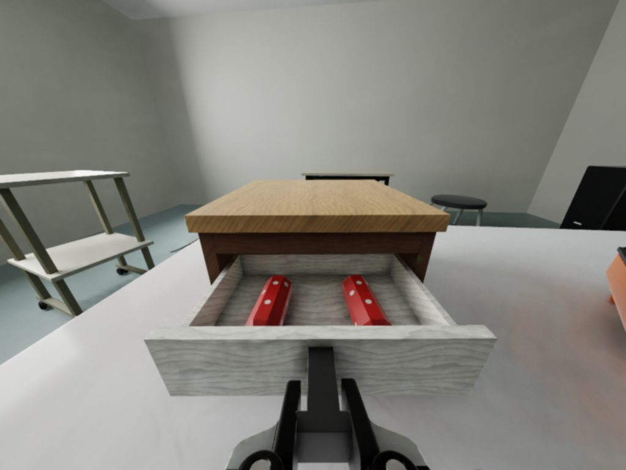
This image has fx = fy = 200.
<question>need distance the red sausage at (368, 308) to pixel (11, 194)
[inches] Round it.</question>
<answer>Roughly 59 inches</answer>
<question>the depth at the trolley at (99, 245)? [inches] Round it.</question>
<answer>Roughly 50 inches</answer>
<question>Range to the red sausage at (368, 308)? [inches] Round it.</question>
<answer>Roughly 5 inches</answer>
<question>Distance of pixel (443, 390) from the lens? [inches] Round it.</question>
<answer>Roughly 4 inches</answer>
